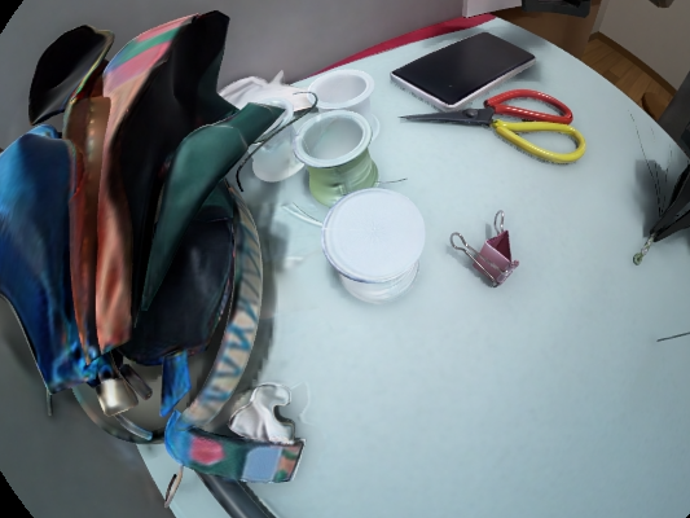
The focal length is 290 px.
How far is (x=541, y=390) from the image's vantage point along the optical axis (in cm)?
12.7

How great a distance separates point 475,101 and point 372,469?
11.32 inches

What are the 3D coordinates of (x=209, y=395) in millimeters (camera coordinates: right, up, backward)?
(-62, -62, -112)

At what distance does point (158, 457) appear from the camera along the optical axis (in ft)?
0.487

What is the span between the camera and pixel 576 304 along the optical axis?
14.0 centimetres

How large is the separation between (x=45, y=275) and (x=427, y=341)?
18.6cm

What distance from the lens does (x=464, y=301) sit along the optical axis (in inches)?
6.16

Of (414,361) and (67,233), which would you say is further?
(414,361)

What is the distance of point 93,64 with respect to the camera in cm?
8.8

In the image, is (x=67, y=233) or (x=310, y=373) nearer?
(x=67, y=233)

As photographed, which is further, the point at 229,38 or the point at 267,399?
the point at 229,38

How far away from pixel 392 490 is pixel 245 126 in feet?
0.706

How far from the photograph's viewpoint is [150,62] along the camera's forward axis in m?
0.076

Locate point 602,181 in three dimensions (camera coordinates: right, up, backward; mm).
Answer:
(209, 62, -164)

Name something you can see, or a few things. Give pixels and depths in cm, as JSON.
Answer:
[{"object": "white thread spool", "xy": [372, 229], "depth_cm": 13.3}, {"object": "crumpled multicolour fabric", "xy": [43, 254], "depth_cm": 6.4}, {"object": "black phone", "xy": [488, 66], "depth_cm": 21.5}, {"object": "pink binder clip", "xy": [496, 253], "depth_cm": 13.2}, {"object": "green thread spool", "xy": [319, 137], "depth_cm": 18.1}]

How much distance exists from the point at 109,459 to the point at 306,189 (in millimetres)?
250

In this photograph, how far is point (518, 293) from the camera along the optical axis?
0.151m

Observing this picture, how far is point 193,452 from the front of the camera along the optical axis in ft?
0.353
